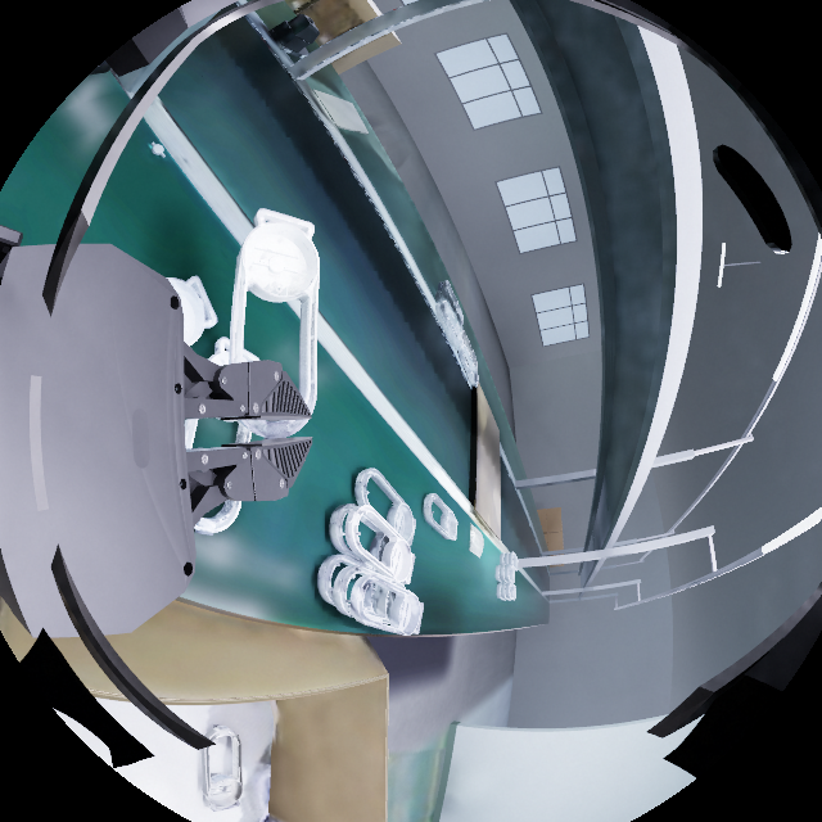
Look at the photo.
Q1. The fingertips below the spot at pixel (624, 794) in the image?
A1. No.

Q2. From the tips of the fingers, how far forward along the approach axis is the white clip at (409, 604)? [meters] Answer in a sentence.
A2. Only counting the approach direction, the white clip at (409, 604) is forward of the fingertip plane by 0.221 m.

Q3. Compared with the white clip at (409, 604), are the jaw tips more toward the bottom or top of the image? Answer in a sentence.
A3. The jaw tips are nearer the top of the image than the white clip at (409, 604).

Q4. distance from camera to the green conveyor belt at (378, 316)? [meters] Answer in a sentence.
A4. Along the camera's viewing axis, the green conveyor belt at (378, 316) is 0.574 m out.

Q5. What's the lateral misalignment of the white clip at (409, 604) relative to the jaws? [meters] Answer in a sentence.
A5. The side-to-side move that centers the gripper on the white clip at (409, 604) is 0.063 m right.

